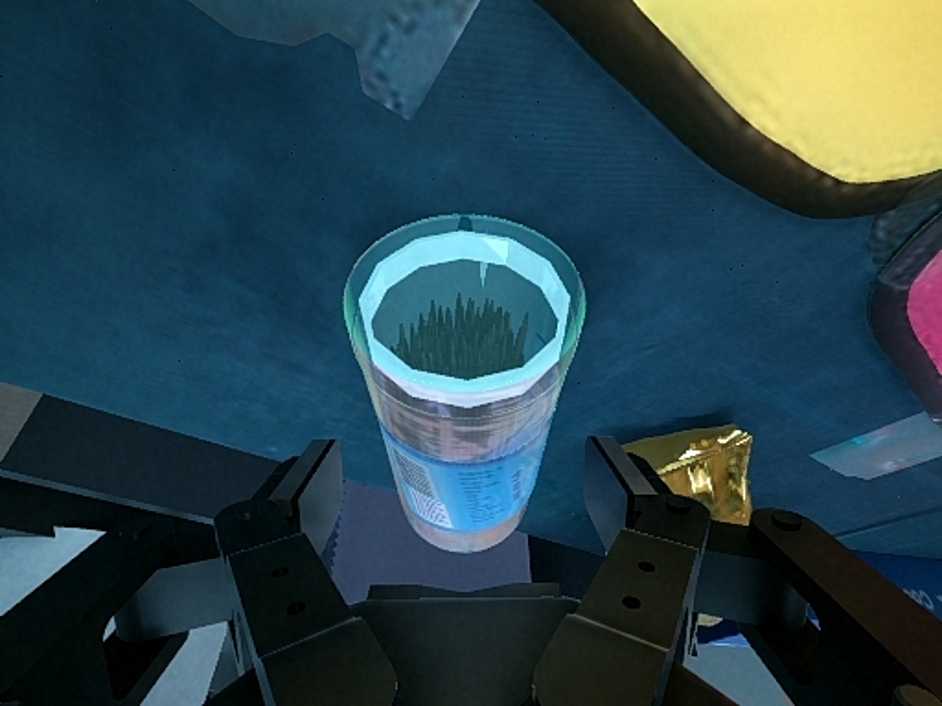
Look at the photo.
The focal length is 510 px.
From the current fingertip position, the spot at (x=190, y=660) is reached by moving sixteen centimetres left, seventeen centimetres down and eleven centimetres forward.
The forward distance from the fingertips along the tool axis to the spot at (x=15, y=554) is nine centimetres.
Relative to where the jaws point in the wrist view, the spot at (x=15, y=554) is nine centimetres down.
